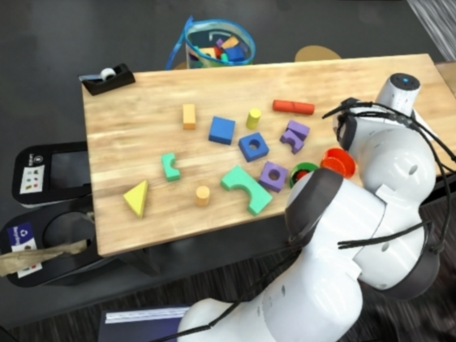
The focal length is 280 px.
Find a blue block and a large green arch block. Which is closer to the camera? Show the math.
Blue block: pixel (250, 140), depth ≈ 92.8 cm
Large green arch block: pixel (256, 205), depth ≈ 84.3 cm
Comparison: 84.3 < 92.8
Answer: large green arch block
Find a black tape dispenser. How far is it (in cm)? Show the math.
Position in the image: (95, 85)
Edge pixels: (84, 85), (132, 73)
Size in the image = sqrt((132 - 84)^2 + (85 - 73)^2) = 49 px
Physical size ≈ 14.8 cm
Depth = focal length * physical size / size in the image = 280 * 14.8 / 49 = 84.6 cm
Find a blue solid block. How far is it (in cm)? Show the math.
Position in the image: (217, 132)
Edge pixels: (219, 142), (224, 118)
Size in the image = sqrt((224 - 219)^2 + (142 - 118)^2) = 25 px
Physical size ≈ 8.3 cm
Depth = focal length * physical size / size in the image = 280 * 8.3 / 25 = 93.0 cm
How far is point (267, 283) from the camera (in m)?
1.756
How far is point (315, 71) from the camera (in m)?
1.167
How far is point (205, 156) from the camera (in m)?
0.912
